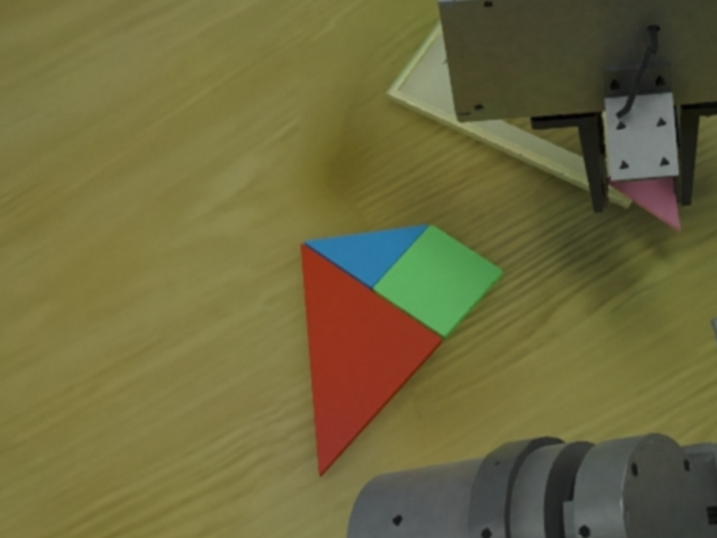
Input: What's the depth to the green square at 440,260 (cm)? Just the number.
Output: 114.9
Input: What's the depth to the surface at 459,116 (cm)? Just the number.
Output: 103.8
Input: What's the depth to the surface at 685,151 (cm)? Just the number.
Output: 107.9
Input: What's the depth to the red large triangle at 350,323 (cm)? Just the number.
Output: 113.8
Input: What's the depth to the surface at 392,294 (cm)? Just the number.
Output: 114.3
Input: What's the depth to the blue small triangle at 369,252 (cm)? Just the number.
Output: 115.6
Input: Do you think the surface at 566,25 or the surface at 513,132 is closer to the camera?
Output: surface at 566,25
